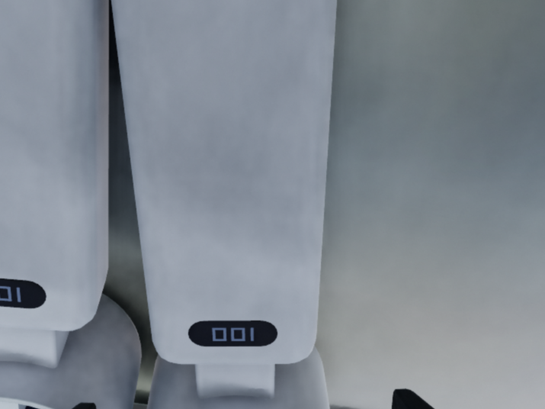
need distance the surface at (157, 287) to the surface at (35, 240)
Looks like 1.1 inches.
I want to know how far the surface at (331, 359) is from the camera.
8.2 inches or so.
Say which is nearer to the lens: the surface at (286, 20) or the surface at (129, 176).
Going with the surface at (286, 20).
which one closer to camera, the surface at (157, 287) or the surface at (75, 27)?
The surface at (75, 27) is closest.
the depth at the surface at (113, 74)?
5.3 inches, roughly.
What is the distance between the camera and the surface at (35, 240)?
It's about 4.8 inches away.
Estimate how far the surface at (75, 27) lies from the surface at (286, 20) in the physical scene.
Approximately 1.5 inches.
